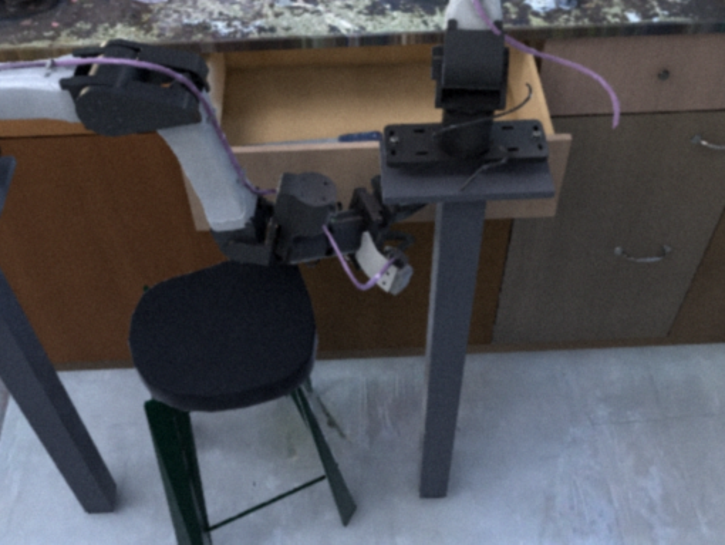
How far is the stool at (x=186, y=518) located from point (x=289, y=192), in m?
about 0.77 meters
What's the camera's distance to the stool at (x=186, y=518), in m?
about 1.54 meters
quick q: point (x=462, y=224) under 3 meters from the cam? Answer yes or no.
yes
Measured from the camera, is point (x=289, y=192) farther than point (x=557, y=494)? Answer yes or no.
no
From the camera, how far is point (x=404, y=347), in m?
about 1.96 meters
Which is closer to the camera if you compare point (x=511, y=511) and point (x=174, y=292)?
point (x=174, y=292)
